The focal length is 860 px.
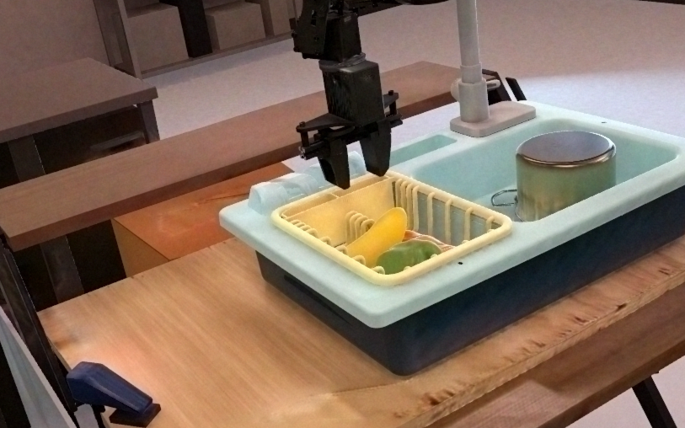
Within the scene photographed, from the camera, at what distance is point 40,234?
83.0 cm

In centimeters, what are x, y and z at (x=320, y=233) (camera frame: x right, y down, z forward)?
(-1.9, 1.8, 76.2)

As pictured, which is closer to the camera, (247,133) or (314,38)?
(314,38)

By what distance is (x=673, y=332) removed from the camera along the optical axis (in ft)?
2.25

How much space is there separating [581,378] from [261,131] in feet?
1.65

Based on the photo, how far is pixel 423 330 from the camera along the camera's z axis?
64.1cm

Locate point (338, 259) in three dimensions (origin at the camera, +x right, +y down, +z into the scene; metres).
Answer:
(-0.003, 0.035, 0.661)

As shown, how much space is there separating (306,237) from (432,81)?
46.1 centimetres

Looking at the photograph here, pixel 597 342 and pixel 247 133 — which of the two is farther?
pixel 247 133

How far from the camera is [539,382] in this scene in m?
0.65

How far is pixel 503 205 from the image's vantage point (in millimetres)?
830

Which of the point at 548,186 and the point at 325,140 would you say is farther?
the point at 548,186

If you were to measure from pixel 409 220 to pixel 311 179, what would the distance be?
99 mm

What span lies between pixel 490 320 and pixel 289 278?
186mm

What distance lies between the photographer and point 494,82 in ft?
3.06

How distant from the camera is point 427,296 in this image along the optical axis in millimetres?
608

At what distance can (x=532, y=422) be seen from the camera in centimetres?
60.8

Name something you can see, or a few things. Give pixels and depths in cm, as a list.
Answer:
- gray toy faucet (476, 89): 87.8 cm
- yellow dish rack (369, 197): 78.3 cm
